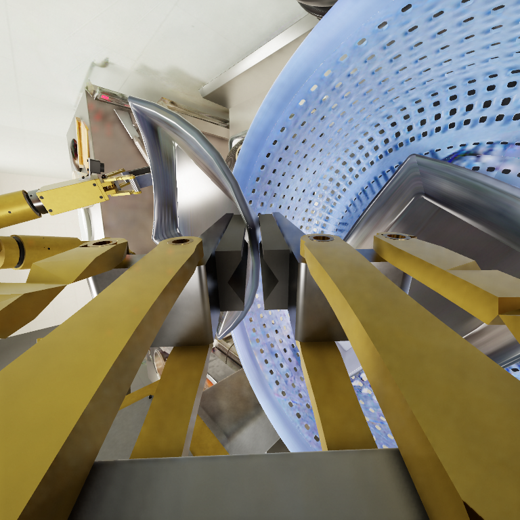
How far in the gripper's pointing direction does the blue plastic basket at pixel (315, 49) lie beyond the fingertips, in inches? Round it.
Looks like 3 in.
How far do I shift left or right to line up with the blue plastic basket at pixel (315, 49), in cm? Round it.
It's 4 cm to the right.
